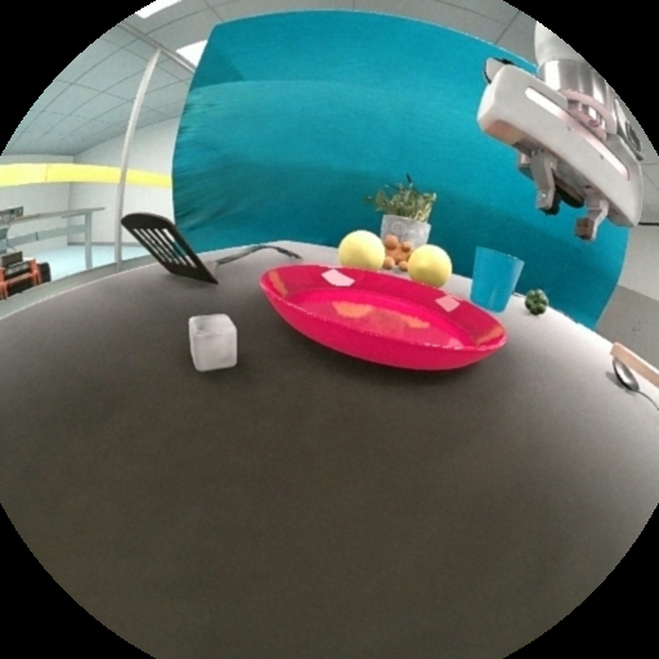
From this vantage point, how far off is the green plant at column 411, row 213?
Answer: 57.4 centimeters
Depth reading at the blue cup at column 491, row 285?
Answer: 30.1 centimeters
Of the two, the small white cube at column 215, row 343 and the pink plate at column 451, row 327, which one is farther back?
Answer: the pink plate
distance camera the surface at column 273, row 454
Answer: 6.7 centimeters
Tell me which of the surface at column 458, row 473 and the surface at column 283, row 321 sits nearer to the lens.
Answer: the surface at column 458, row 473
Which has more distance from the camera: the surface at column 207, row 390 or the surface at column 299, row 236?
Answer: the surface at column 299, row 236
